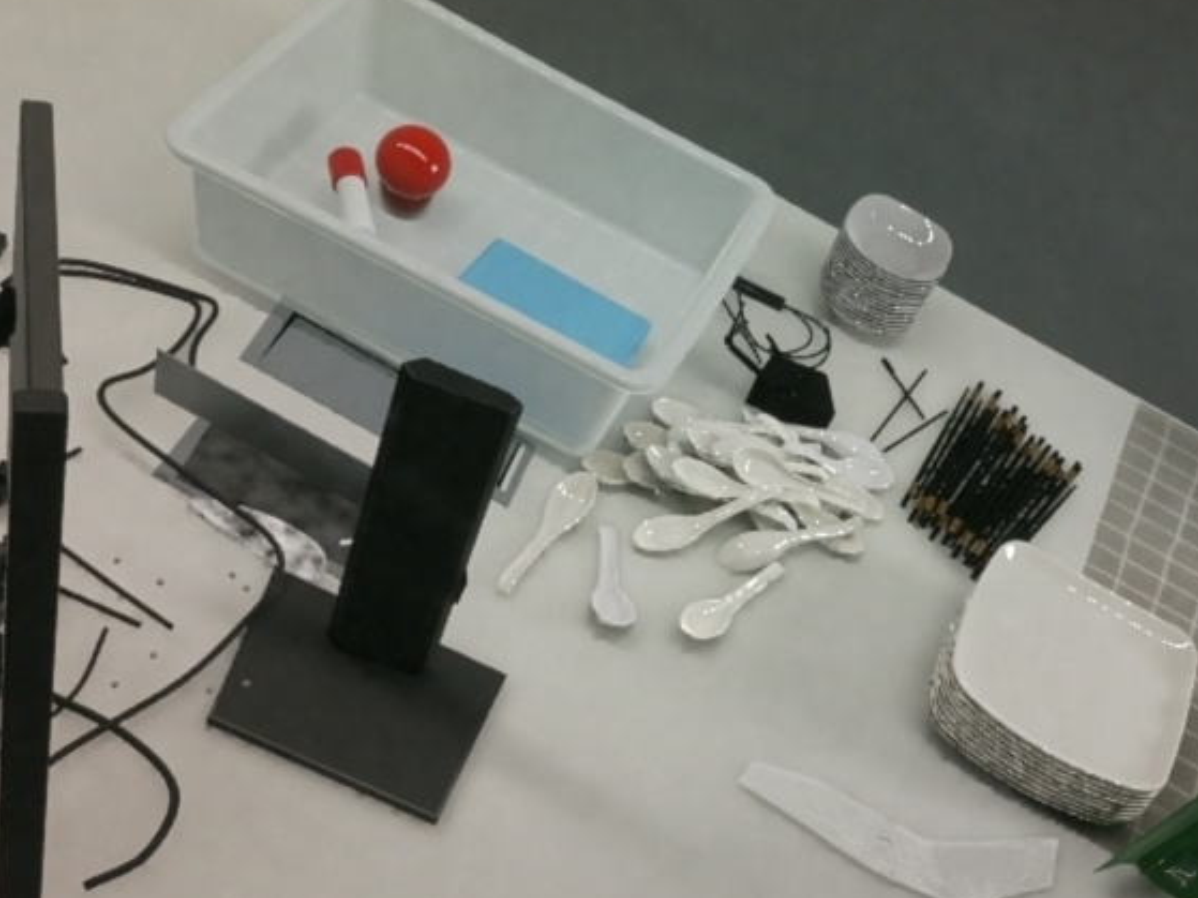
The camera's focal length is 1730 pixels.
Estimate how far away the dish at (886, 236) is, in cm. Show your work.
True size ≈ 12.6 cm
Edges: (848, 211), (944, 269)
Size in pixels = √((944 − 848)² + (269 − 211)²) = 112 px
Depth = focal length × true size ÷ size in pixels = 1730 × 12.6 ÷ 112 = 194.6 cm
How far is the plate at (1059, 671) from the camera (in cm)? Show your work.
True size ≈ 23.8 cm
Edges: (966, 608), (1182, 731)
Size in pixels = √((1182 − 966)² + (731 − 608)²) = 249 px
Depth = focal length × true size ÷ size in pixels = 1730 × 23.8 ÷ 249 = 165.4 cm
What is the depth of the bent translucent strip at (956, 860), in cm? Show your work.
True size ≈ 25.2 cm
Edges: (790, 816), (1052, 886)
Size in pixels = √((1052 − 790)² + (886 − 816)²) = 271 px
Depth = focal length × true size ÷ size in pixels = 1730 × 25.2 ÷ 271 = 160.9 cm
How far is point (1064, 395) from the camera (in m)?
2.064
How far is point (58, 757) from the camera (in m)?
1.305
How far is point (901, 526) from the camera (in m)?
1.816
